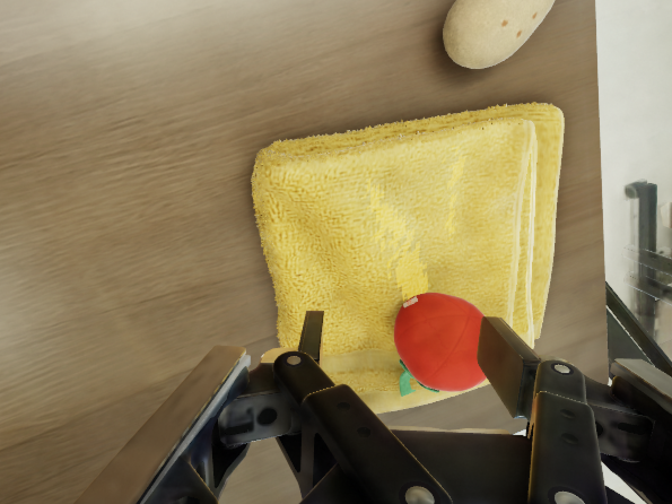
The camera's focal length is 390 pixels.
The point at (62,89) or the point at (591,492): which one is farther away from the camera? The point at (62,89)
The point at (350,270) or the point at (586,311), which one's closer? The point at (350,270)
Checking: how far is the point at (453,67) from my camera right now? Roughly is fine. Say it as you would aloud. Twenty-one centimetres
How far into the scene is the tan potato toy located at (486,42), counting from the camera? Roughly is fine. Say it as you would aloud. Eighteen centimetres
How much distance separates the camera from the red tomato plush located at (434,327)? Roughly is fine. Say it as you would aloud. Nineteen centimetres
Less than 10 centimetres between the lens and the point at (88,418)? True or false? False
Distance of the point at (98,278) from camera < 13 centimetres? True or false? False
Length of the straight line joining the point at (453,67) and the red tomato plush located at (434,327)? Roughly is fine. Say it as you would aloud. Fourteen centimetres
